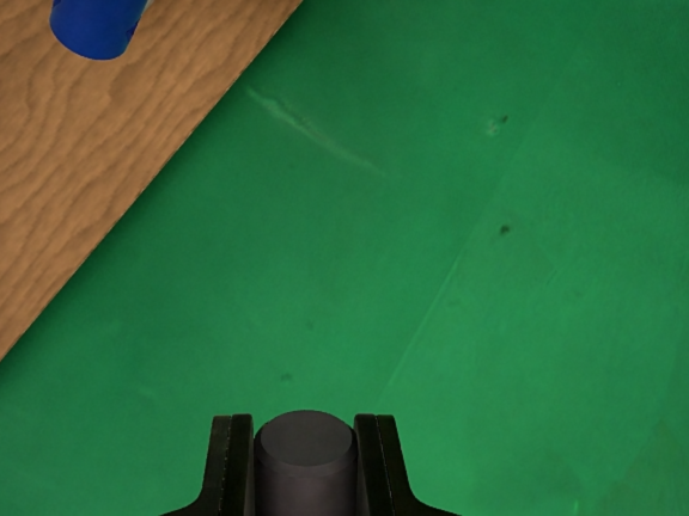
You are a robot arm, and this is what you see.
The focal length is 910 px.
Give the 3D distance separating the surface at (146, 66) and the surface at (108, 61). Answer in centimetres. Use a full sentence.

In the real scene, the surface at (146, 66) and the surface at (108, 61) are separated by 1.2 centimetres, point to point.

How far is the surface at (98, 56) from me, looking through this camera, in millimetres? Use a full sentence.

The surface at (98, 56) has a depth from the camera of 188 millimetres.

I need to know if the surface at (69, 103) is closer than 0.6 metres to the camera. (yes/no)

yes

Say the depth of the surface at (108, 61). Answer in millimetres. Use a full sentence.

The range from the camera to the surface at (108, 61) is 277 millimetres.

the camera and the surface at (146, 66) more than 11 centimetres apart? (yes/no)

yes

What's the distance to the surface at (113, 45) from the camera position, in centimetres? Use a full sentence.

The surface at (113, 45) is at a depth of 18.7 centimetres.

